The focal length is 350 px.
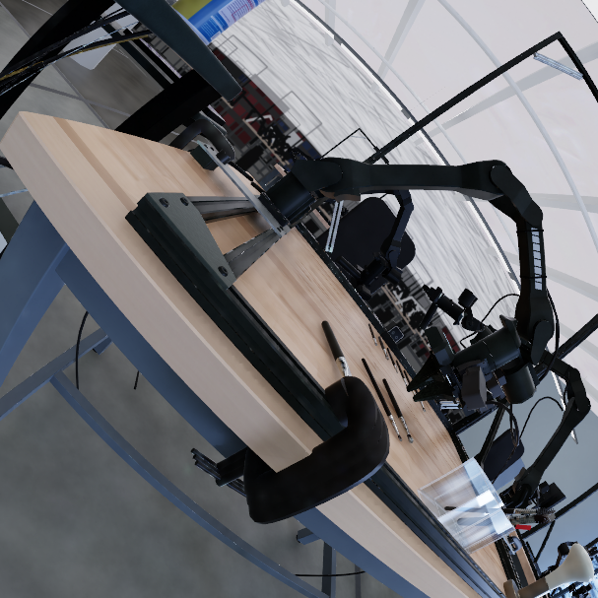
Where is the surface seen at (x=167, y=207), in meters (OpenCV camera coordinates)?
(-0.082, -0.059, 0.208)

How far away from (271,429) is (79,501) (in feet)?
2.604

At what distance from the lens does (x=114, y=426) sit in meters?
0.908

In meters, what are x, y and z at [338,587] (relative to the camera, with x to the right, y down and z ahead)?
(0.196, 1.252, 1.175)

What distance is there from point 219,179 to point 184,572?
98.4 cm

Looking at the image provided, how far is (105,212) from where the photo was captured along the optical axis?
0.186 m

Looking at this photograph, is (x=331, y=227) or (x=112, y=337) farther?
(x=331, y=227)

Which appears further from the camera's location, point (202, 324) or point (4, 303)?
point (4, 303)

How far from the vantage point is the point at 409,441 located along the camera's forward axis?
45.9 centimetres

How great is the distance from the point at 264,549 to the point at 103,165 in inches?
50.94

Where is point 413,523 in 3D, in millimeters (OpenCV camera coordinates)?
(104, 195, 256)

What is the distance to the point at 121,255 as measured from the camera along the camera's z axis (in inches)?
7.18

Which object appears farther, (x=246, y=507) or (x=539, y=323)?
(x=246, y=507)

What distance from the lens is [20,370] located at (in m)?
0.728

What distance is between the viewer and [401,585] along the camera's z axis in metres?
0.319

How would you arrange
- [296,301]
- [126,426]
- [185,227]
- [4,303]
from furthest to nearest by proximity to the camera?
[126,426] > [296,301] > [4,303] > [185,227]

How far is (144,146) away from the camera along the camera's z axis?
324 millimetres

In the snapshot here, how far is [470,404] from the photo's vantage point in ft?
1.609

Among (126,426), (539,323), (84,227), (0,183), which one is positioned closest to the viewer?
(84,227)

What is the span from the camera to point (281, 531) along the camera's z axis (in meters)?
1.184

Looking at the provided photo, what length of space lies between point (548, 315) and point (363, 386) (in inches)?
17.45

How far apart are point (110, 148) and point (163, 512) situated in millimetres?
975

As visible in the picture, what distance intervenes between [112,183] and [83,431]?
867 millimetres
